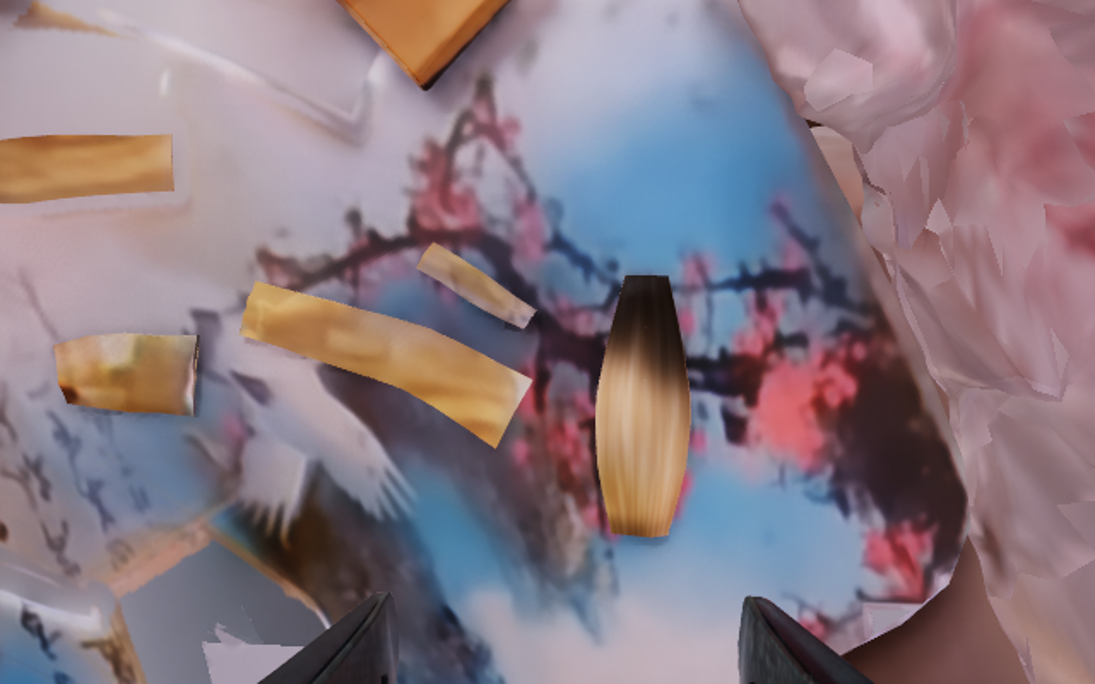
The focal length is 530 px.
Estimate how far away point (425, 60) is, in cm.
17.4
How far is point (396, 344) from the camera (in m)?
0.189
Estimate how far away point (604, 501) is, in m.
0.188
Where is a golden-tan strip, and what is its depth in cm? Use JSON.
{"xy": [497, 389], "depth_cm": 18.8}
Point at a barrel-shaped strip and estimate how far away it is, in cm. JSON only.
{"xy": [639, 383], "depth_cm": 18.4}
